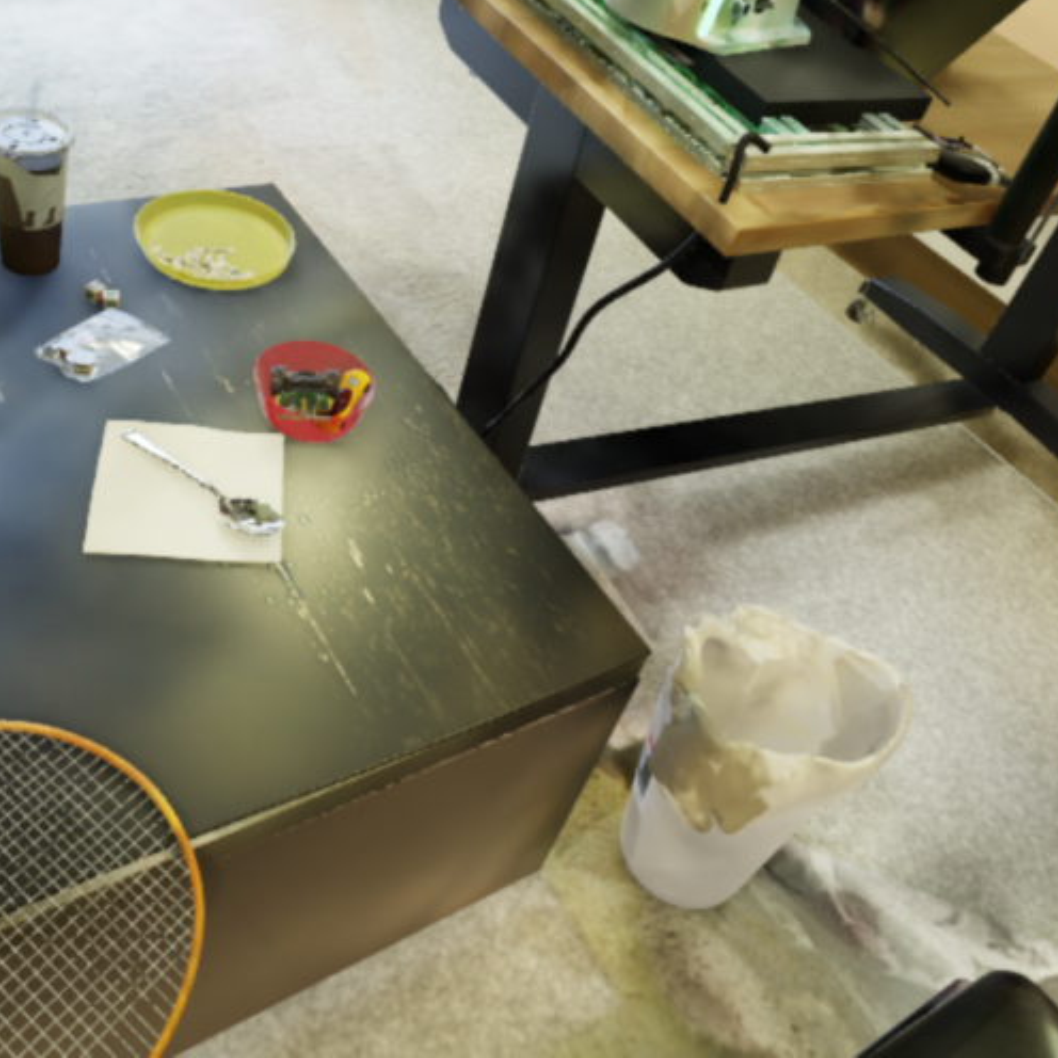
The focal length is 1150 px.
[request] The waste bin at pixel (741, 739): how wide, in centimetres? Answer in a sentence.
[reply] From the image, the width of the waste bin at pixel (741, 739) is estimated at 20.0 cm.
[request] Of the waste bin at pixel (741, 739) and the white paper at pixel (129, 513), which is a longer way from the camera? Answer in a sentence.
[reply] Of the waste bin at pixel (741, 739) and the white paper at pixel (129, 513), the one sitting further away is the waste bin.
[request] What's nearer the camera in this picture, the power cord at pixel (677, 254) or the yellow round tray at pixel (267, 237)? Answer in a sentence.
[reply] Of the power cord at pixel (677, 254) and the yellow round tray at pixel (267, 237), the camera is closer to the power cord.
